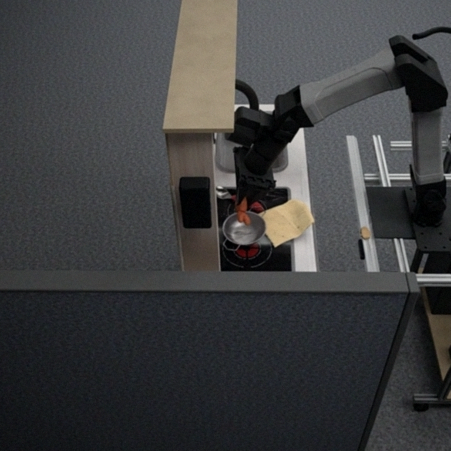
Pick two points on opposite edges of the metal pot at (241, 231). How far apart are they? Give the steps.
True span ≈ 9.8 cm
Edge pixels: (224, 235), (264, 221)
Apparent span = √((264 − 224)² + (235 − 221)²) = 42 px
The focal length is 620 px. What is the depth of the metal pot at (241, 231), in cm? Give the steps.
Depth = focal length × true span ÷ apparent span = 620 × 9.8 ÷ 42 = 144.7 cm
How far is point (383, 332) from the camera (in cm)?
114.7
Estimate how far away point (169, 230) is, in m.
2.28
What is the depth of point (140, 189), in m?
2.43
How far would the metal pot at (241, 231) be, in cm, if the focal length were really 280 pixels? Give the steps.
Depth = focal length × true span ÷ apparent span = 280 × 9.8 ÷ 42 = 65.3 cm
